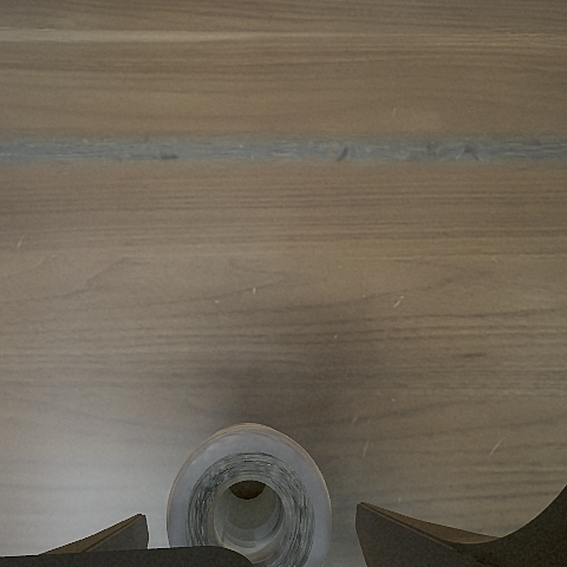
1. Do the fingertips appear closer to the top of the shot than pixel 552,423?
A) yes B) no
B)
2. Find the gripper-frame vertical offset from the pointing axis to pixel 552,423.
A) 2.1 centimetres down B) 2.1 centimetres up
A)
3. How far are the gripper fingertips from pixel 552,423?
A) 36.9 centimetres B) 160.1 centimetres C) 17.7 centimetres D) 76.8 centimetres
C)
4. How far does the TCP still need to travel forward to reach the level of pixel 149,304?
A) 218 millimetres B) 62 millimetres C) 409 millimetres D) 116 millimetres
D)
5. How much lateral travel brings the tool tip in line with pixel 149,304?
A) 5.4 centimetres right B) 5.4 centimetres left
B)
